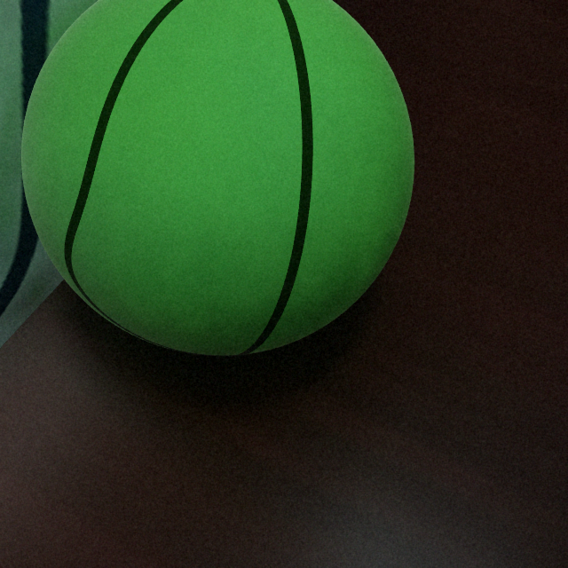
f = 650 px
Given the spot at 177,355 and the green ball at 201,168, return the one farther from the camera.
The spot at 177,355

How far away does the spot at 204,370 sit from the point where this was shot (centimeters)?
Approx. 26.5 centimeters

I'd like the distance from the camera to the spot at 493,123. In centimeters, please.
Approx. 33.9 centimeters

From where this photo was taken, how far away is the spot at 451,149 (centimeters)?
Approx. 32.9 centimeters

Tell me the distance from the viewpoint to the spot at 36,467. In centimeters, please.
Approx. 24.5 centimeters

